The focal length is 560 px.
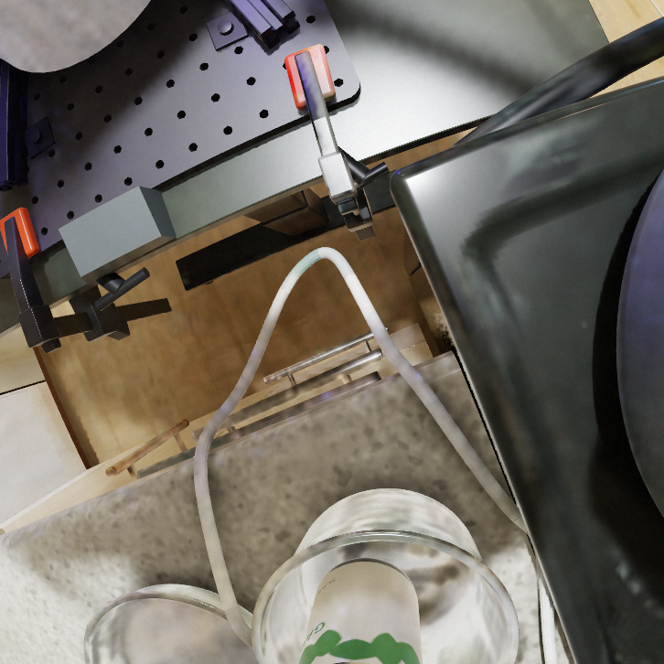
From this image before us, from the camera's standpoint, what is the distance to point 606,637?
0.22m

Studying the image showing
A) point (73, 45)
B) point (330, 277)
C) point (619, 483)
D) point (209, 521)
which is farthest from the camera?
point (330, 277)

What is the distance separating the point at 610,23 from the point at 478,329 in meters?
1.25

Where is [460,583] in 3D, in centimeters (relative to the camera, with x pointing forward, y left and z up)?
(26.1, -6.4, -12.9)

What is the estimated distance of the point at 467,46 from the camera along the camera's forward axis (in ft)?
1.08

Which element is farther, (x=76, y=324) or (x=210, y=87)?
(x=76, y=324)

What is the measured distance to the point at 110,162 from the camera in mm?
355

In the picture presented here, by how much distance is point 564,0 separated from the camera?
0.32 metres

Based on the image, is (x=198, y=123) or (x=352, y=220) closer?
(x=198, y=123)

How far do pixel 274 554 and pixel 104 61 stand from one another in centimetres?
34.6

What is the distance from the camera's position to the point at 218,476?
0.916ft

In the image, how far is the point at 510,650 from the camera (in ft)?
0.61

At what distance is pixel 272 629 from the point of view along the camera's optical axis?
0.21m

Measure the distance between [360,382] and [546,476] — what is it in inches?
6.18

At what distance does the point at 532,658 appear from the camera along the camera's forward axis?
0.27 meters

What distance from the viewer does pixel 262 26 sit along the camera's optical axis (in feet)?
1.01

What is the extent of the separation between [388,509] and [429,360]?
0.09 metres

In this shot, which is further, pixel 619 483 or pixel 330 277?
pixel 330 277

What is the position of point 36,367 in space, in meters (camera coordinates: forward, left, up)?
(1.124, 0.659, -0.070)

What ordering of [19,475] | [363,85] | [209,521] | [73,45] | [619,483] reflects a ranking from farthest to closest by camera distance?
[19,475] > [363,85] > [73,45] > [209,521] > [619,483]

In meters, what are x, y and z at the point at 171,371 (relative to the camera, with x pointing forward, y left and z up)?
(1.241, 0.368, -0.088)

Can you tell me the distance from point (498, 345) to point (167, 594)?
0.674 feet

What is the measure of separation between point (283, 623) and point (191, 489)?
90mm
